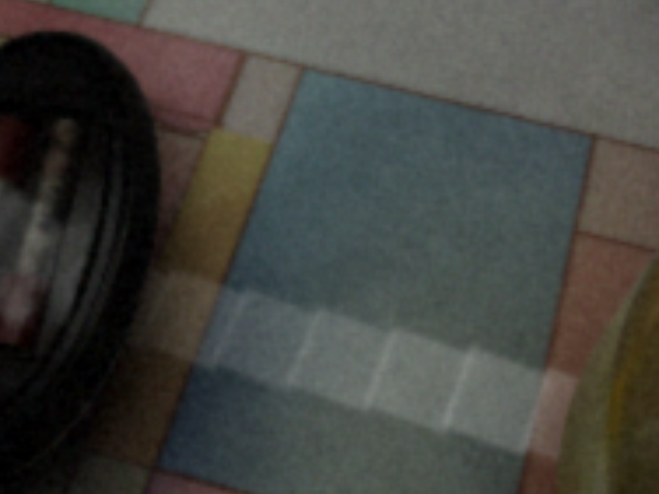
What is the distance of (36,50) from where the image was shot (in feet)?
0.622

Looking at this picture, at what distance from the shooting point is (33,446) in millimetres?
161

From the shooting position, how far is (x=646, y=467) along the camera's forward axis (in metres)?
0.126

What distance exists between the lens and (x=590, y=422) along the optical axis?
0.142 meters

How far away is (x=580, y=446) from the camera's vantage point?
5.81 inches
